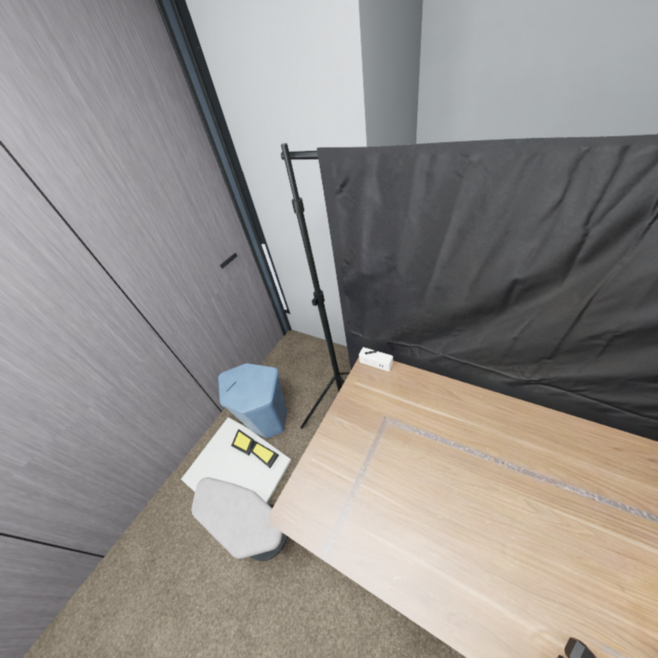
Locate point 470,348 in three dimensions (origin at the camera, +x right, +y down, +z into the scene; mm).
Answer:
(507, 69, 1066)

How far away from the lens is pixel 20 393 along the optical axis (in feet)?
3.64

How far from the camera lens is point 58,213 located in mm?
1074

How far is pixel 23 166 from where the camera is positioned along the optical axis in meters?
0.97

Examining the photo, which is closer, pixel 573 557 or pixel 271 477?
pixel 573 557

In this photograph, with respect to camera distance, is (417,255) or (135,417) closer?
(417,255)

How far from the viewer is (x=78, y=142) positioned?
107.4 centimetres

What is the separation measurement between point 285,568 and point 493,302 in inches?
59.37

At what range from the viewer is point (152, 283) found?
1435 mm

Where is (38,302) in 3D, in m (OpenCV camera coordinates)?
(-1.061, -0.095, 1.087)

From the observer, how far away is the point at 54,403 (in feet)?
3.97

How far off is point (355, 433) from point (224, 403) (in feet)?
2.88

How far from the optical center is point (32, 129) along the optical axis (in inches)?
38.13

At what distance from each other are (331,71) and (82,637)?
2.65 metres

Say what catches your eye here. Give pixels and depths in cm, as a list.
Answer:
- blue bin (265, 417): 170.1 cm
- white box (374, 358): 120.6 cm

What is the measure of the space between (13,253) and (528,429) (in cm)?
180.9

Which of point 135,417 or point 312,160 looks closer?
point 312,160

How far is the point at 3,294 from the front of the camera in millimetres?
1004
